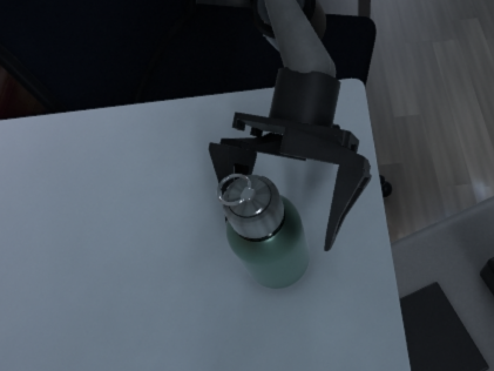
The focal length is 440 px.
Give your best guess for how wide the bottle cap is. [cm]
4.3 cm.
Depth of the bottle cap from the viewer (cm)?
32.4 cm.
